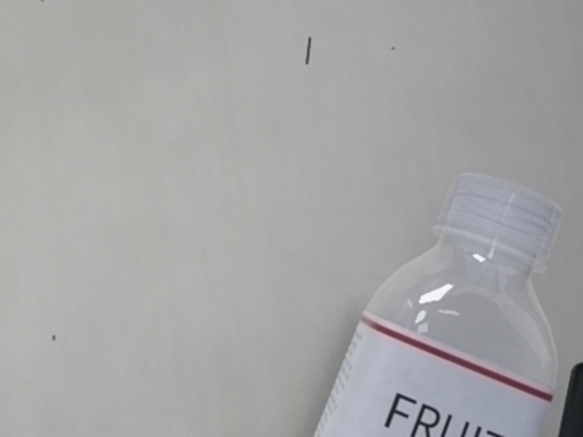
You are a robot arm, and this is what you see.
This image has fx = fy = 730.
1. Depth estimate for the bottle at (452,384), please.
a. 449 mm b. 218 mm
b
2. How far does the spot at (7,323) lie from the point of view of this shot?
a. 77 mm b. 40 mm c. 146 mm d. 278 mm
d
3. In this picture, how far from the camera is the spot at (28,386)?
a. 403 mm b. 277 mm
b
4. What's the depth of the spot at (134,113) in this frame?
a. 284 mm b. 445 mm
a
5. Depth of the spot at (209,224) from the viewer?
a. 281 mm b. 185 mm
a
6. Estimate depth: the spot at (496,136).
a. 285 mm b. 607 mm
a
